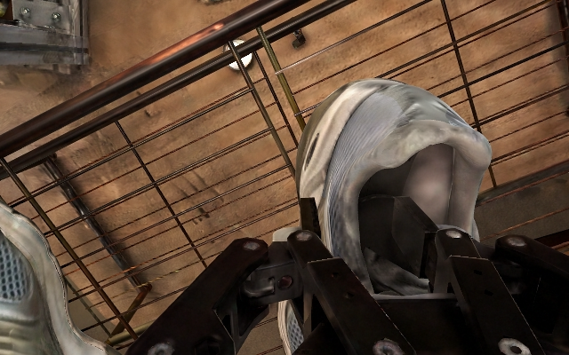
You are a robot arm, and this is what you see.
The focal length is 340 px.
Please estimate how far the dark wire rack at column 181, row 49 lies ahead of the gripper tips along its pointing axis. Approx. 8.0 centimeters.
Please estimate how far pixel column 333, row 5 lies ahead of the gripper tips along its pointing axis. Approx. 25.1 centimeters.
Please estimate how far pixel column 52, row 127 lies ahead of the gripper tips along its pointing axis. Approx. 8.2 centimeters.
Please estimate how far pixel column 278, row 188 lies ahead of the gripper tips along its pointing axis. Approx. 39.6 centimeters.
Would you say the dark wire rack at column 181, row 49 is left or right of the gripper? Left, judging by the image.
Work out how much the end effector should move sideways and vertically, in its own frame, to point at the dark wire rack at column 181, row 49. Shift 10.0 centimeters left and 8.0 centimeters up.
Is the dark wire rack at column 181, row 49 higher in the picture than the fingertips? Yes.
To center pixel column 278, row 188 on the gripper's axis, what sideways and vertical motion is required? Shift 4.4 centimeters left and 13.5 centimeters down.
